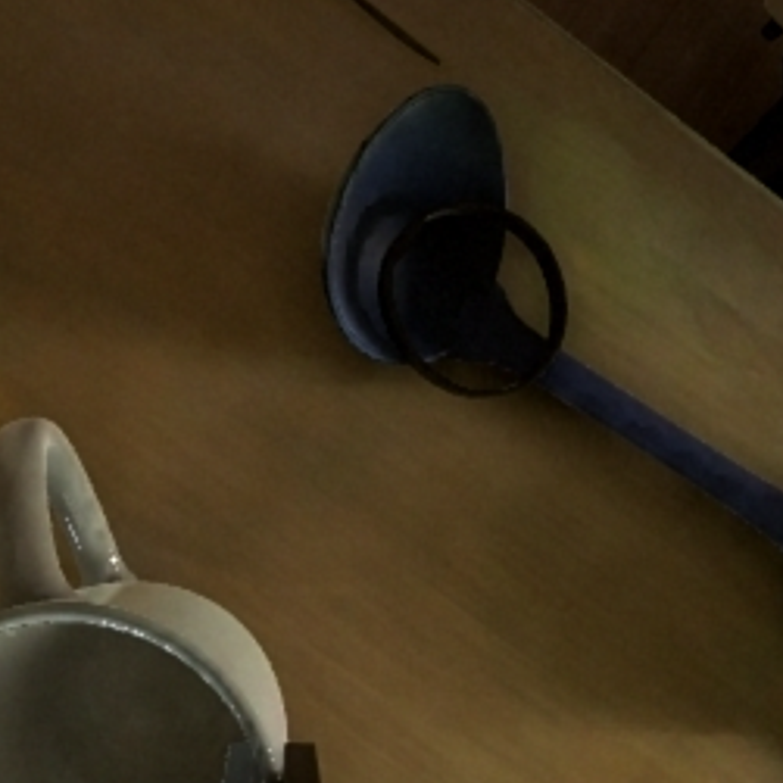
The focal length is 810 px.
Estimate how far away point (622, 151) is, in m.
0.29
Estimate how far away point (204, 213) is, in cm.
28.2
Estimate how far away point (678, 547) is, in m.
0.29
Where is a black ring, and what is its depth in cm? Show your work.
Pixel: (432, 375)
Opposite edges: (429, 209), (519, 389)
Apparent size = sqrt((519 - 429)^2 + (389 - 209)^2) = 201 px
Physical size: about 6.5 cm
Distance from the camera = focal length * physical size / apparent size = 810 * 6.5 / 201 = 26.2 cm
